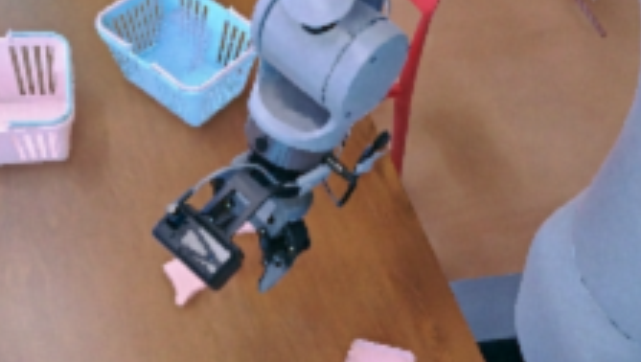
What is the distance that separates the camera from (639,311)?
510 millimetres

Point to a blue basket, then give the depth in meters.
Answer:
(194, 90), 0.763 meters

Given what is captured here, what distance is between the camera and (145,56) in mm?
892

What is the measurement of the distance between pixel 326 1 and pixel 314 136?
4.01 inches

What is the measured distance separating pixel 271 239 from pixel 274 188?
0.086 meters

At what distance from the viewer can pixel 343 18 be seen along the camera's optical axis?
492 mm

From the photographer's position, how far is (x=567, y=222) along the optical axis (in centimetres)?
61.1

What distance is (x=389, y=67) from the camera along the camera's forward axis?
509 mm

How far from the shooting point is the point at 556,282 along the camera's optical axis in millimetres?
597

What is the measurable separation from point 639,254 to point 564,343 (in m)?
0.133

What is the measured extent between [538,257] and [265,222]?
0.253 meters

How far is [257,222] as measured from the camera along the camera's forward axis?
0.613 meters

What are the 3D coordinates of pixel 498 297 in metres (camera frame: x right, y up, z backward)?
(0.314, -0.206, -1.194)

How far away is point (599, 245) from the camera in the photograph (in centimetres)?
53.6

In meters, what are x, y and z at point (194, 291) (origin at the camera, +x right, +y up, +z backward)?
(-0.129, -0.116, -0.708)

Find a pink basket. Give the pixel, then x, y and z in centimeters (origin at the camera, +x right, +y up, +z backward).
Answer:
[21, 130], at (-29.7, 4.7, -70.7)
